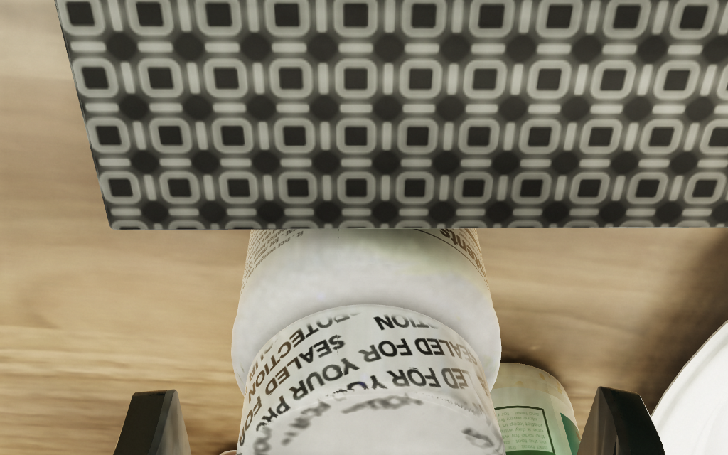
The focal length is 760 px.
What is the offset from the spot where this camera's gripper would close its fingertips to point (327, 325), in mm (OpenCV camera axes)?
(-9, -15, -28)

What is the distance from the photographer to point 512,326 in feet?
0.694

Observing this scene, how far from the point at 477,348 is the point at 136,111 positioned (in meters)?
0.063

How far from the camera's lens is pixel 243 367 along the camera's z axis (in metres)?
0.126

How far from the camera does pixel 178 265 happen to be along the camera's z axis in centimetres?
19.6

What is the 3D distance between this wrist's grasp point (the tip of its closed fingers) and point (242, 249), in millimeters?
69

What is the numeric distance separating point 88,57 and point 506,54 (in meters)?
0.054

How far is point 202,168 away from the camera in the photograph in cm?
10.8

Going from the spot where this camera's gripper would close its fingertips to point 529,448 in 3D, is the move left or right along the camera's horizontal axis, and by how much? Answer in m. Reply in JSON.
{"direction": "right", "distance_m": 0.038}

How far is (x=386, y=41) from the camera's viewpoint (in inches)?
3.83

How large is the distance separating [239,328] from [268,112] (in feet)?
0.128

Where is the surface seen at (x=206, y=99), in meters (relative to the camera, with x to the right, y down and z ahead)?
(-0.021, -0.017, 0.102)

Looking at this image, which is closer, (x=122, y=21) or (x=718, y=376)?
(x=122, y=21)

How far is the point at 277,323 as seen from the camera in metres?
0.119

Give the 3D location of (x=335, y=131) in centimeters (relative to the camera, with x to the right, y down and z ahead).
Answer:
(-0.4, -1.3, 10.5)

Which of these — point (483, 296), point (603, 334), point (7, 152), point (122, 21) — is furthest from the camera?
point (603, 334)

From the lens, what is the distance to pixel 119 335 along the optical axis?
21.1 cm

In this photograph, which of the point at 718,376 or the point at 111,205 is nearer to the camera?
the point at 111,205

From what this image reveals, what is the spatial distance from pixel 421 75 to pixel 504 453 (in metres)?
0.055

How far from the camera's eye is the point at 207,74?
10.0 centimetres

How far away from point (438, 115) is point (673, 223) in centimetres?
4.1

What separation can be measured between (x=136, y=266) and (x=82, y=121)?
4.3 centimetres

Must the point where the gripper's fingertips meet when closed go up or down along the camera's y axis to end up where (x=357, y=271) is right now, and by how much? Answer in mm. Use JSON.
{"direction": "up", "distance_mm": 23}

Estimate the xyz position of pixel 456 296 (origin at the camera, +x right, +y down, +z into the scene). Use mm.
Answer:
(14, 11, 119)

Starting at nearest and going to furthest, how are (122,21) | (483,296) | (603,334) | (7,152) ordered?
(122,21)
(483,296)
(7,152)
(603,334)

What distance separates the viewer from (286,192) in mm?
111
